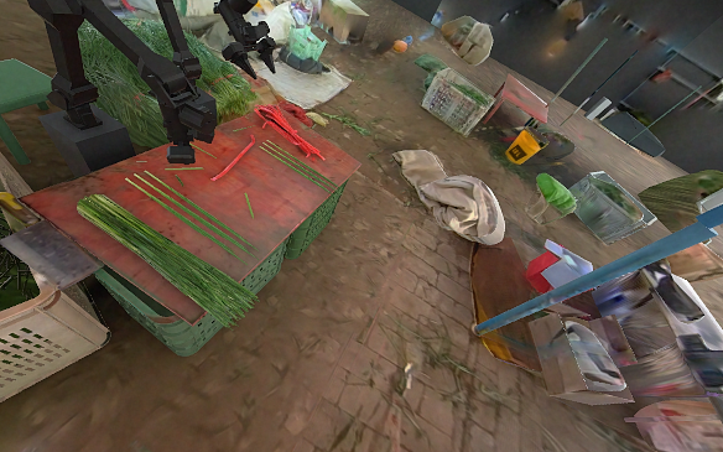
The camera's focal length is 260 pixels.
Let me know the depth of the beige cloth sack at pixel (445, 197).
177.5 centimetres
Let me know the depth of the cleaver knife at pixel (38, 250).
60.7 centimetres
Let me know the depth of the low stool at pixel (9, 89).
95.8 centimetres
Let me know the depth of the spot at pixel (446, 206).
174.8 centimetres
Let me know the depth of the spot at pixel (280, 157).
104.5 centimetres
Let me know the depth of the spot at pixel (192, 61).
95.8 centimetres
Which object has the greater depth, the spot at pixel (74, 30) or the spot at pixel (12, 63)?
the spot at pixel (12, 63)
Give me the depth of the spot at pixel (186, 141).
74.0 centimetres
